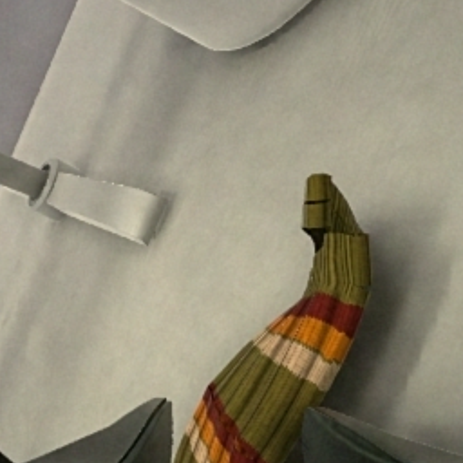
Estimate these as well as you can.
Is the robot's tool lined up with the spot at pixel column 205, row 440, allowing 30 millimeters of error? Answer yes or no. No
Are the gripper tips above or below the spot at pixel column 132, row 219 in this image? Below
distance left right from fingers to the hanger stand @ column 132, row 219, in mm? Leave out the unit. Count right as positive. -50
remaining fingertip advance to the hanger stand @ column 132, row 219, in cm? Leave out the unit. 17.8
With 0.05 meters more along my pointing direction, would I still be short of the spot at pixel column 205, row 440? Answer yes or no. No
